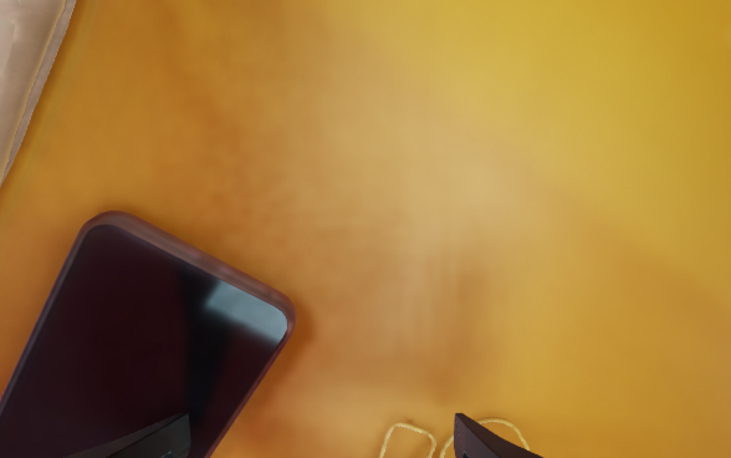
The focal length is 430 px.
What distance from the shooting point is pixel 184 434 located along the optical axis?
157mm

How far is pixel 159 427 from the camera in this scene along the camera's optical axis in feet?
0.460

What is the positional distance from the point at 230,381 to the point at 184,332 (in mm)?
26

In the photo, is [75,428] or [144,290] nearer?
[144,290]

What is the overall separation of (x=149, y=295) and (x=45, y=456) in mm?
88

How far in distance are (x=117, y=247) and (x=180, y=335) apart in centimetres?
3.7

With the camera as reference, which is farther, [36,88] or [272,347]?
[272,347]

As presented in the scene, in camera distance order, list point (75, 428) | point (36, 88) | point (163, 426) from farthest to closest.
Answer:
point (75, 428)
point (163, 426)
point (36, 88)

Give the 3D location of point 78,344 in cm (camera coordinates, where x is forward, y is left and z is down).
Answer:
(15.0, 10.1, 4.0)

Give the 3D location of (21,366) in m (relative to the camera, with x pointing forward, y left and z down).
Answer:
(0.151, 0.122, 0.049)

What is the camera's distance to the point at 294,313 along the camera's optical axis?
15.1 centimetres

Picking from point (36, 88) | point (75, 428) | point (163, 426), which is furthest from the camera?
point (75, 428)

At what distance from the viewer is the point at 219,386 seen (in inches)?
6.27

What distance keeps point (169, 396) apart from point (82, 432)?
39mm

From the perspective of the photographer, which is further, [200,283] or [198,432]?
[198,432]

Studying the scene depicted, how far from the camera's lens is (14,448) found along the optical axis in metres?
0.165

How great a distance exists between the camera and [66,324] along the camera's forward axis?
5.77 inches

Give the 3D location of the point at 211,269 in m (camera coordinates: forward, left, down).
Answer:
(0.141, 0.051, 0.013)

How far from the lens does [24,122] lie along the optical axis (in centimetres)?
12.3

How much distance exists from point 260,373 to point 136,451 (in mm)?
44

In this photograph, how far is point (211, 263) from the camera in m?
0.142

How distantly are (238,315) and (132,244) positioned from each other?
4.1cm

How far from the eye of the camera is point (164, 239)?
0.452 feet
